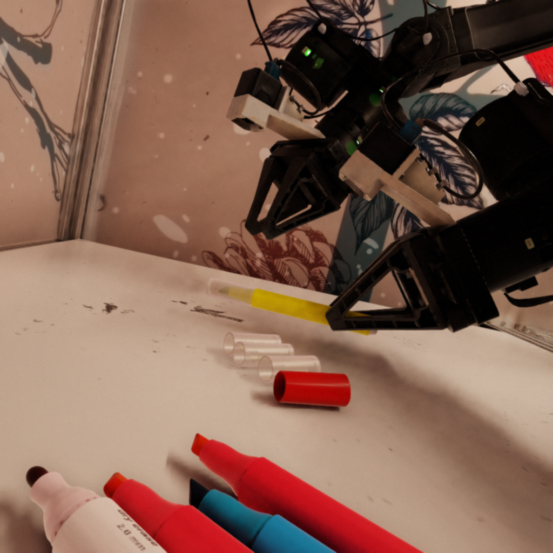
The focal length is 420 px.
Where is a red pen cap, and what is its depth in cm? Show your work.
Pixel: (291, 382)
Edges: (273, 385), (350, 390)
Span in pixels = sqrt((350 - 273)^2 + (390 - 385)^2) = 77 px
Physical span ≈ 4.0 cm
Distance from the camera = focal length * physical span / span in pixels = 420 * 4.0 / 77 = 21.8 cm
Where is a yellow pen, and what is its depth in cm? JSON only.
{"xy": [294, 305], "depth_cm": 32.0}
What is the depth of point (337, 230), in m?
0.723
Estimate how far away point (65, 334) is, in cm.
24.0
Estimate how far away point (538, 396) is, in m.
0.349
